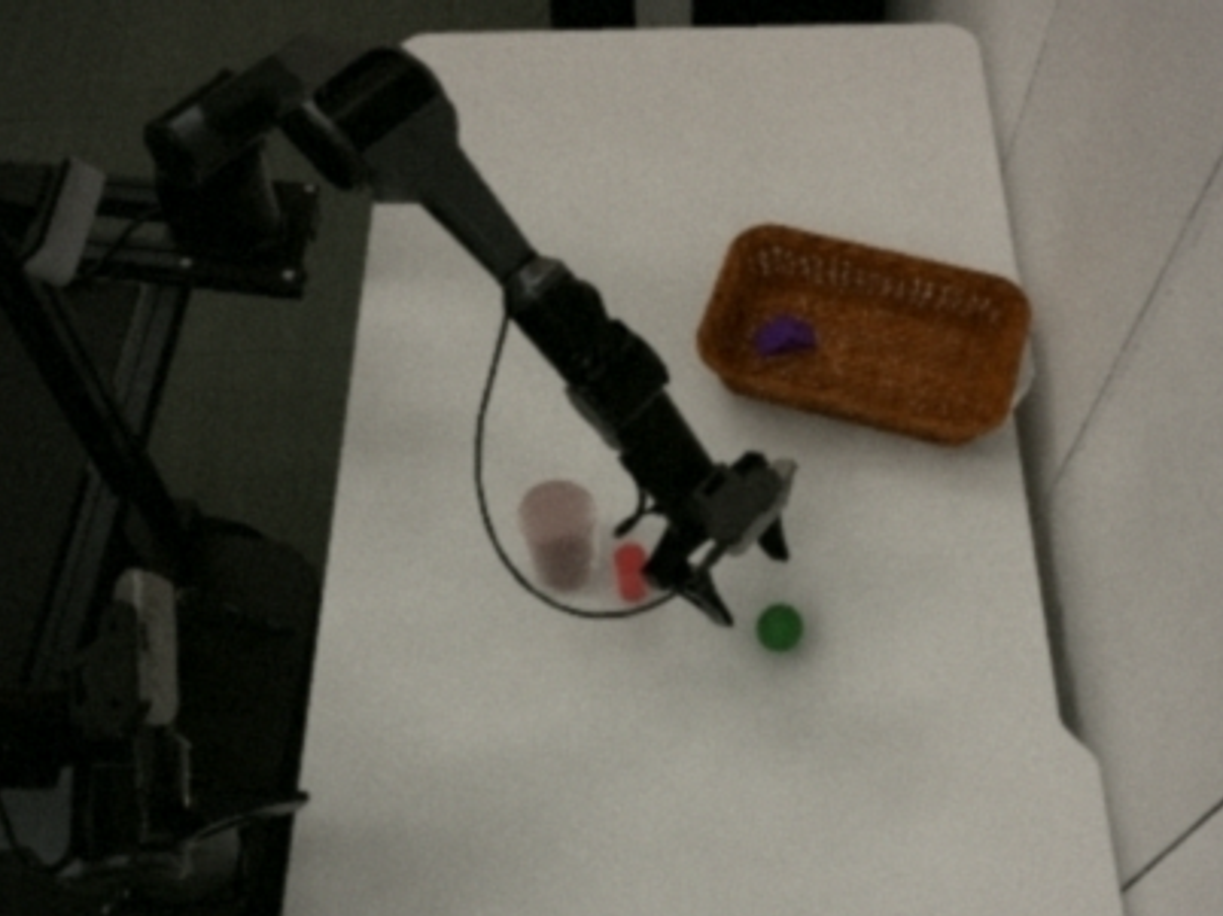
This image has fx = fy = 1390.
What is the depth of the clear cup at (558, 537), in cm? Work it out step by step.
True size ~ 10.0 cm
Edge pixels: (558, 480), (558, 593)
Size in pixels = 593 - 480 = 113 px
Depth = focal length * true size / size in pixels = 1390 * 10.0 / 113 = 123.0 cm
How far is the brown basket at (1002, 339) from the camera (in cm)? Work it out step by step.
True size ~ 29.8 cm
Edge pixels: (712, 296), (1019, 373)
Size in pixels = sqrt((1019 - 712)**2 + (373 - 296)**2) = 317 px
Depth = focal length * true size / size in pixels = 1390 * 29.8 / 317 = 130.7 cm
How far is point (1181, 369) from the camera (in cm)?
100.8
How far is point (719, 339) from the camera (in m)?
1.32
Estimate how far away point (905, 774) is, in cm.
115.5
